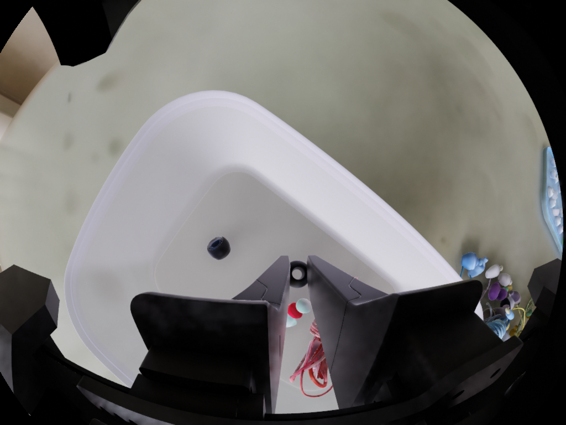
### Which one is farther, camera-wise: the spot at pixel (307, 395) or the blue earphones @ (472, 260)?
the blue earphones @ (472, 260)

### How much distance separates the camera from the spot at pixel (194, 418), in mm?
22 mm

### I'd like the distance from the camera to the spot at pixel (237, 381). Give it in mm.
33 mm

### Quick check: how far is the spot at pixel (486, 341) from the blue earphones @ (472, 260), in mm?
130 mm

